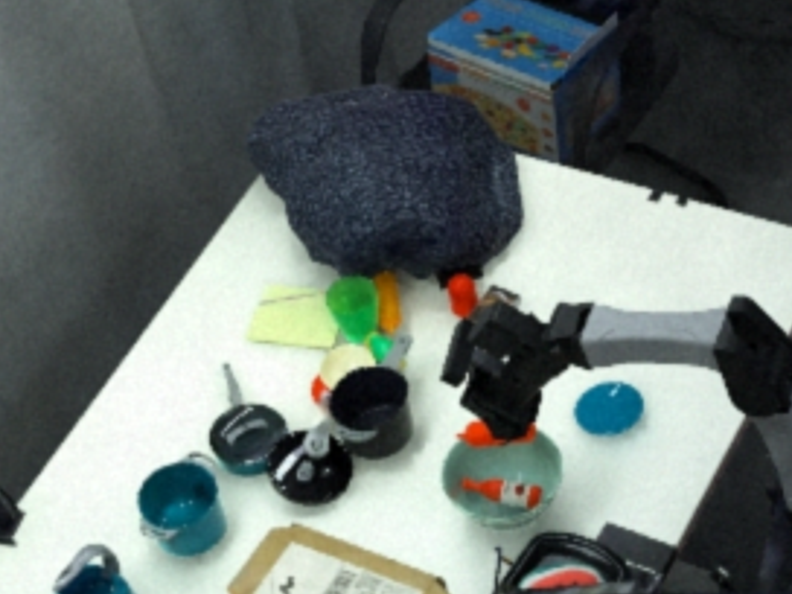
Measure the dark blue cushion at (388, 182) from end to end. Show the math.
True size: about 36.5 cm
Endpoints: (285, 201), (514, 161)
Size in the image = sqrt((514 - 285)^2 + (201 - 161)^2) = 232 px
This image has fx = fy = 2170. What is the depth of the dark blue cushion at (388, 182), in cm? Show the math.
Distance from the camera = focal length * true size / size in the image = 2170 * 36.5 / 232 = 341.4 cm
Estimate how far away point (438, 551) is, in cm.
299.5
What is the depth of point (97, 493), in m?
3.12
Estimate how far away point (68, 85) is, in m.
3.35
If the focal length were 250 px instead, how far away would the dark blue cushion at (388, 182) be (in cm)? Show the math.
Distance from the camera = focal length * true size / size in the image = 250 * 36.5 / 232 = 39.3 cm
